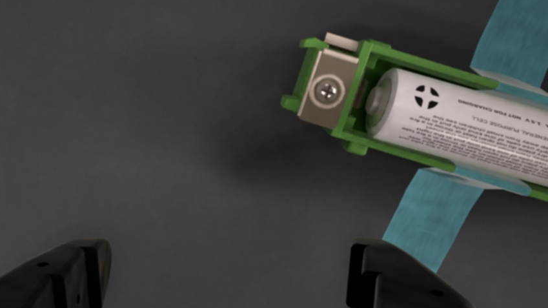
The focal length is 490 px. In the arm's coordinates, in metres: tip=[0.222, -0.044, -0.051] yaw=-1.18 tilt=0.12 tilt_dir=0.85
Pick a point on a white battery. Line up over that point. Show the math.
White battery: pixel (439, 129)
Going straight down, the gripper lands at: (213, 199)
Error right in the image ≈ 0.043 m
Error up in the image ≈ 0.020 m
Image right, in the arm's axes = (cos(yaw), sin(yaw)) = (cos(-1.18), sin(-1.18)) = (0.381, -0.925)
Image up, in the arm's axes = (-sin(yaw), cos(yaw)) = (0.925, 0.381)
Move = error right * image right + error up * image up = 0.043 * (0.381, -0.925) + 0.020 * (0.925, 0.381) = (0.035, -0.032) m
New position = tip + move = (0.222, -0.044) + (0.035, -0.032) = (0.257, -0.076) m
Length of the move = sqrt(0.035^2 + (-0.032)^2) = 0.047 m
Already lined up (within 0.02 m)? 0.047 >= 0.02, so no
